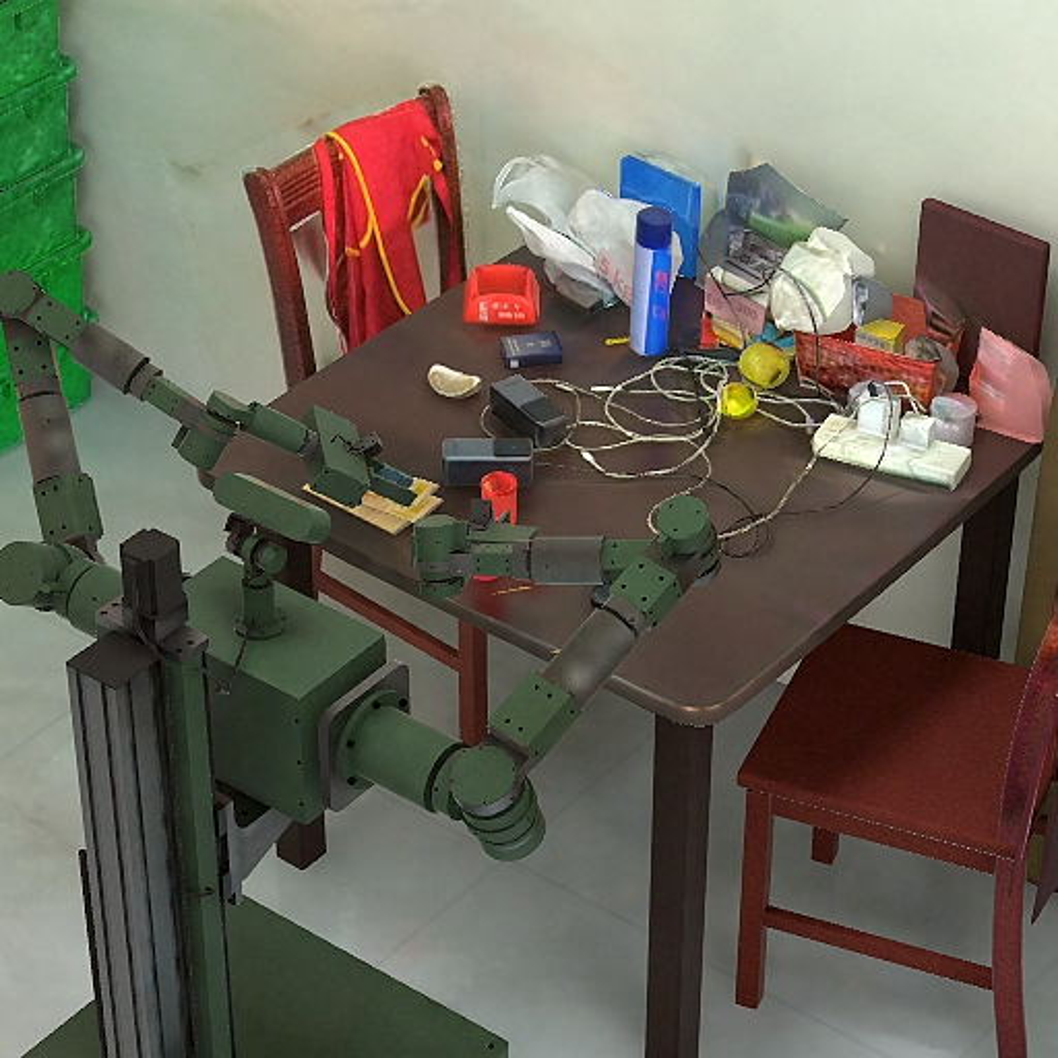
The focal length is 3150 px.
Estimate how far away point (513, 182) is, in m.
4.927
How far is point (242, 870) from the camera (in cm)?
394.4
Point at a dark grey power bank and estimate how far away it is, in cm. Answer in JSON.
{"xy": [534, 406], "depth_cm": 455.1}
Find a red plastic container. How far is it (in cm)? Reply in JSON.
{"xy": [517, 288], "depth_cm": 490.0}
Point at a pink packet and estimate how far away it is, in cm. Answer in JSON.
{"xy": [1013, 406], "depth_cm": 455.7}
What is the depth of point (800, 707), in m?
4.566
